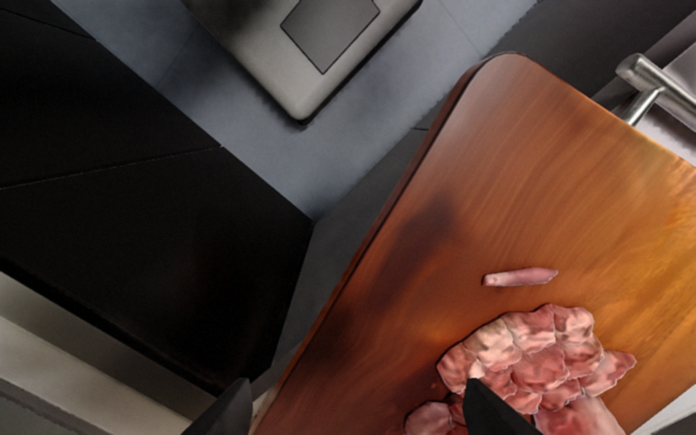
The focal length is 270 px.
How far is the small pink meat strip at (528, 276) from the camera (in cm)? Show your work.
True size ~ 4.8 cm
Edge pixels: (483, 280), (556, 274)
Apparent size = sqrt((556 - 483)**2 + (280 - 274)**2) = 73 px
Distance from the camera = focal length * true size / apparent size = 270 * 4.8 / 73 = 17.8 cm
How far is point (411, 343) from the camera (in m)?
0.21
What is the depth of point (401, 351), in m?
0.21
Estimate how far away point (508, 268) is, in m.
0.19
